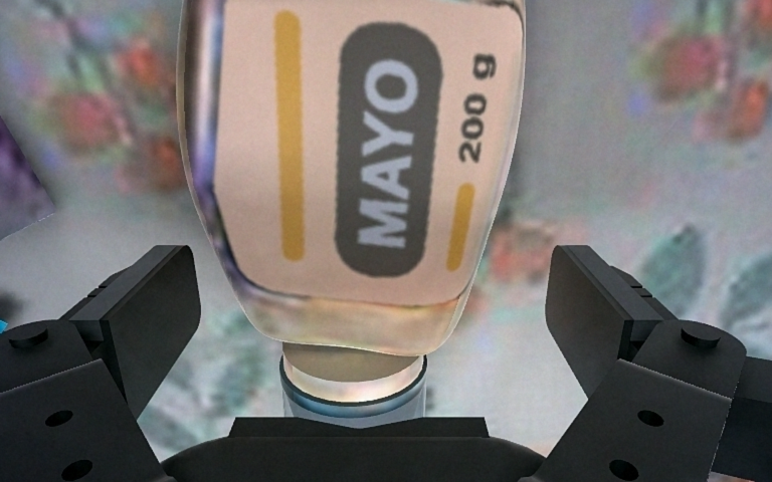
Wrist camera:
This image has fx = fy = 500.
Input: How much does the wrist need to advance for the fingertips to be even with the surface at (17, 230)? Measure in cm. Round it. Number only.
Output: 1
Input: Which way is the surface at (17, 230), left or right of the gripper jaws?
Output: left
